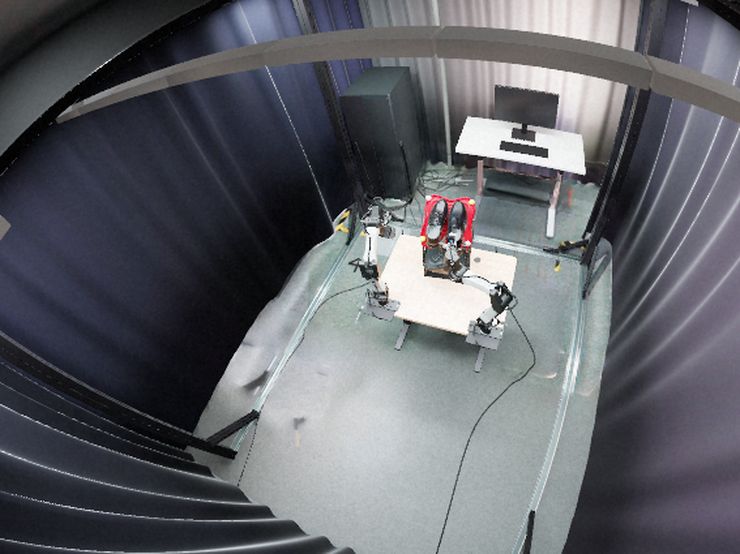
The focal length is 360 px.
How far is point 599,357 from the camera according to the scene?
2.28m

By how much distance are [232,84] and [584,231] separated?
10.474ft

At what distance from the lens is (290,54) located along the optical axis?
19.36 inches

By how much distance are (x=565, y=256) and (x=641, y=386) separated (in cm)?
157.1

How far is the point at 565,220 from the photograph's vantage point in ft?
10.06

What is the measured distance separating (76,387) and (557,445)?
2.79m

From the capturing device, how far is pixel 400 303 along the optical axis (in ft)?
6.86

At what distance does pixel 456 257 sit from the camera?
1.65m

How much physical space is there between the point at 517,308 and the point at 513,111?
64.42 inches

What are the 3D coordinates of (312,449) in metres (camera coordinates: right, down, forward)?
(-0.404, 1.235, 2.329)

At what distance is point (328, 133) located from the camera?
2906 mm

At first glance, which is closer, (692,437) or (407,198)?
(692,437)

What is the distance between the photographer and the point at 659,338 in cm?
140.2

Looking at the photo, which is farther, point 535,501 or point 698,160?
point 535,501

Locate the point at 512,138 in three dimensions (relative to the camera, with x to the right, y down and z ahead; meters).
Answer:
(1.237, -1.190, 2.761)

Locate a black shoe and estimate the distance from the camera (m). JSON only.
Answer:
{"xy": [441, 206], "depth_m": 1.885}

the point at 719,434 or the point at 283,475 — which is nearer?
the point at 719,434

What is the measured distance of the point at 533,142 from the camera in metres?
2.69
